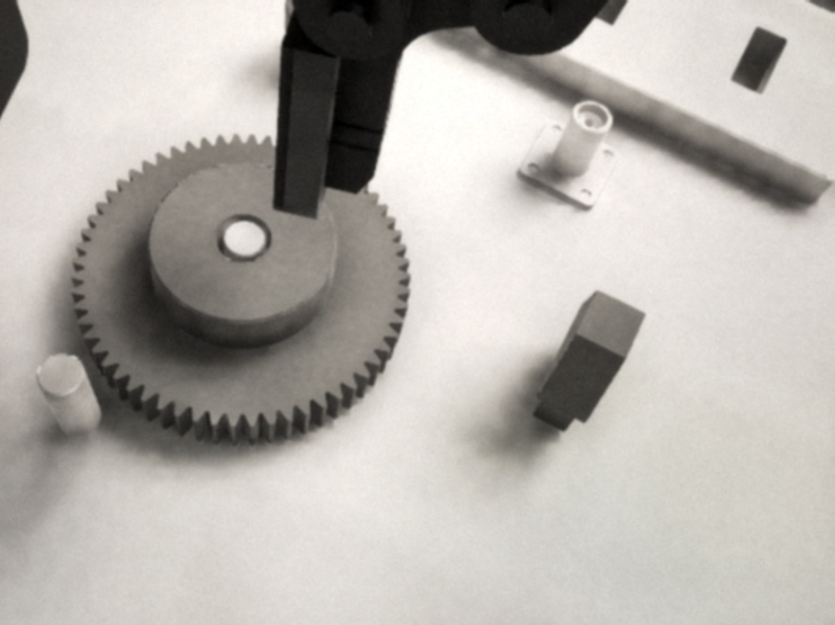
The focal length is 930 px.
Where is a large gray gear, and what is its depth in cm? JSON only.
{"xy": [320, 334], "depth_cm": 16.9}
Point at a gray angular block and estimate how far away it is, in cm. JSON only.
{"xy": [597, 331], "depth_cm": 15.5}
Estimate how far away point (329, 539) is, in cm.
16.2
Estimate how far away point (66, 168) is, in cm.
19.4
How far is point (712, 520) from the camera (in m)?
0.168
